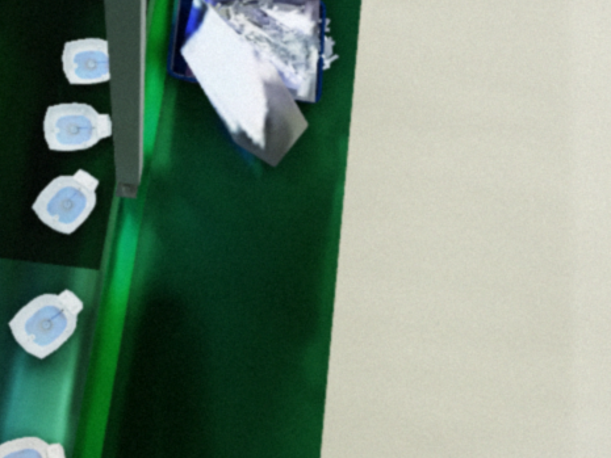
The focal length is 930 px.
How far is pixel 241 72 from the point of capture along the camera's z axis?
5.920 feet

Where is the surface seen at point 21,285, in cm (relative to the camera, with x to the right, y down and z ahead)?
(-49.6, 9.5, 169.5)

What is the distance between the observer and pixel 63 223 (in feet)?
5.66

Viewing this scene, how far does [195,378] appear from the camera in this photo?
5.576 feet

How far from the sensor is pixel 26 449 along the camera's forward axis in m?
1.63

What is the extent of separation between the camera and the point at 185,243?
1.75 meters

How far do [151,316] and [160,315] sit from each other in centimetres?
1.6

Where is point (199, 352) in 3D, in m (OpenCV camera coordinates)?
(-0.188, 0.216, 1.711)

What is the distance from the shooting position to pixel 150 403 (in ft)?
5.51

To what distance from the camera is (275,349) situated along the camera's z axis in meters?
1.73

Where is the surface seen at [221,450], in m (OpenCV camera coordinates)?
(-0.143, 0.379, 1.679)

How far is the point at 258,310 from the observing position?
1.75m

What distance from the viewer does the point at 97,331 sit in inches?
66.41
